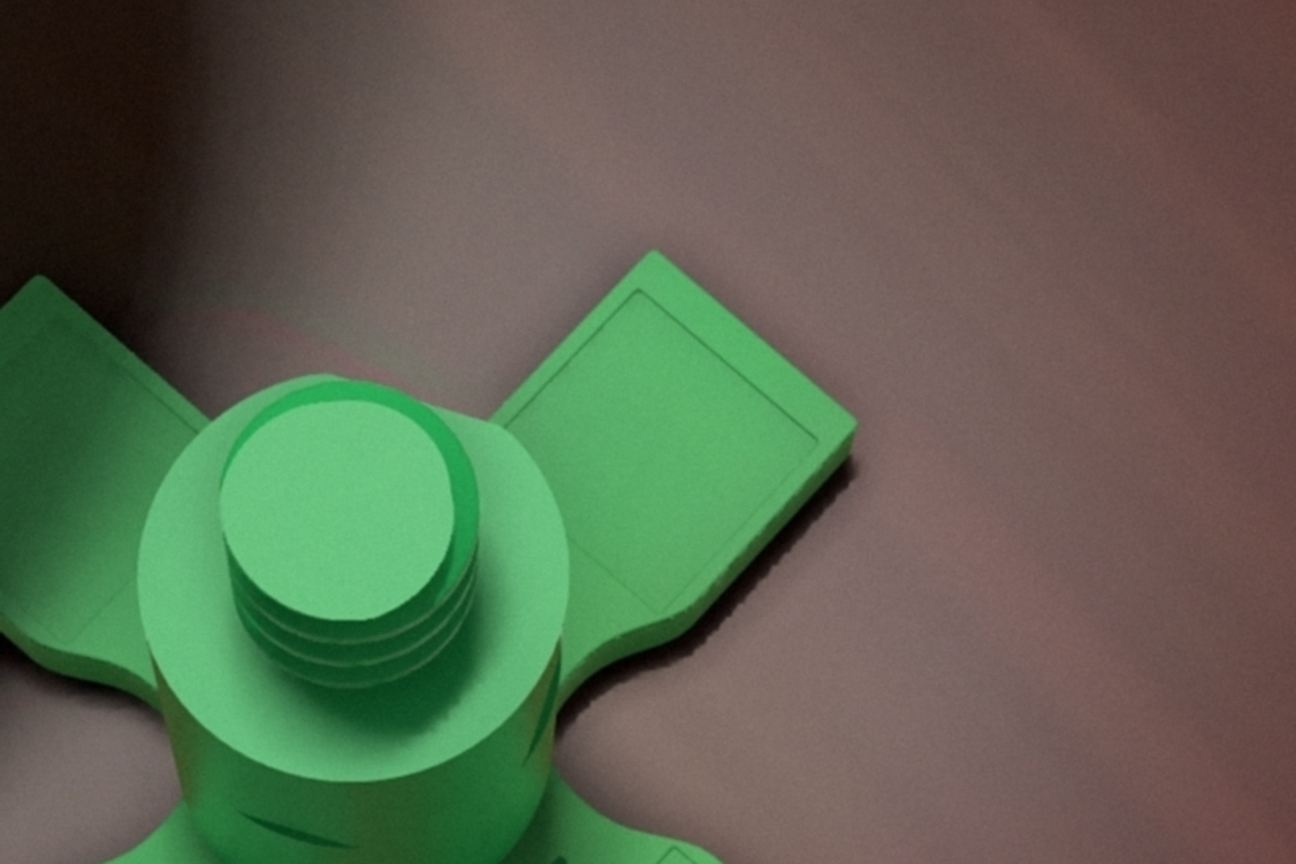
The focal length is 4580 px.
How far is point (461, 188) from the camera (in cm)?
54.8
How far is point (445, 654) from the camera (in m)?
0.45
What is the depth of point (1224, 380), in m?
0.55
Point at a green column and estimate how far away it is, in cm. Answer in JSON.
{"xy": [374, 578], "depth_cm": 42.3}
